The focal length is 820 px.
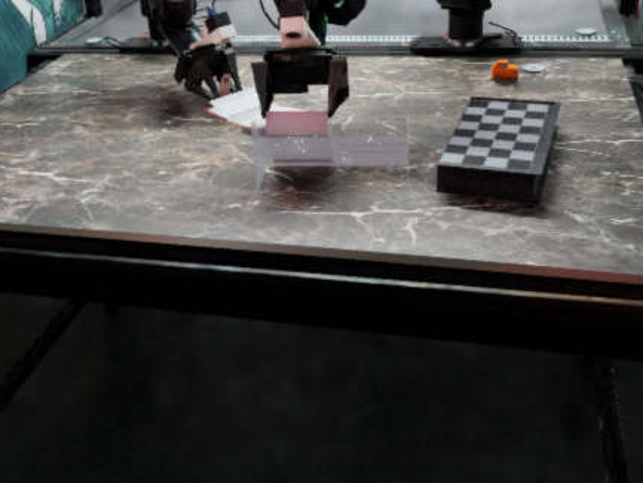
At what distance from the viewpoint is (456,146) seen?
3.582 ft

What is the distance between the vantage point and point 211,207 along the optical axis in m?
1.05

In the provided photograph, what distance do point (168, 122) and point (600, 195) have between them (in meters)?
0.67

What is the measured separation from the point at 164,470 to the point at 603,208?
1079mm

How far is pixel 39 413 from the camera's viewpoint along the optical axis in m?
1.85

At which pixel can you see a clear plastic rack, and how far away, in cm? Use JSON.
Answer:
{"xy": [333, 137], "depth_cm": 103.7}

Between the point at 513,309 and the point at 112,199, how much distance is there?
533 millimetres

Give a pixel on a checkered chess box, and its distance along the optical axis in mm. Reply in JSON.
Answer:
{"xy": [516, 161], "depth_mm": 1045}

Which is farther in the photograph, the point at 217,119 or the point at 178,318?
the point at 178,318

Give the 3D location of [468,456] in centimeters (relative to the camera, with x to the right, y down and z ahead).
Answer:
(29.0, 42.7, 171.6)

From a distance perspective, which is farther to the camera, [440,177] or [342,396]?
[342,396]

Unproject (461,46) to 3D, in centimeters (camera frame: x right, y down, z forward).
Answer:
(25.7, -36.0, 152.5)

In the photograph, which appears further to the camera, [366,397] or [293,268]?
[366,397]

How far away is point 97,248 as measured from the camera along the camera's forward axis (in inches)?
39.91

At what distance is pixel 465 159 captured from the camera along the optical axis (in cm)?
105.5

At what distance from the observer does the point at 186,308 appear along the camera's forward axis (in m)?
1.00

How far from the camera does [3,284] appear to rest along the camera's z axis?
1.06 meters

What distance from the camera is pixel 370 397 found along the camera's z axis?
1.87 meters

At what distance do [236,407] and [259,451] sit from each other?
5.63 inches
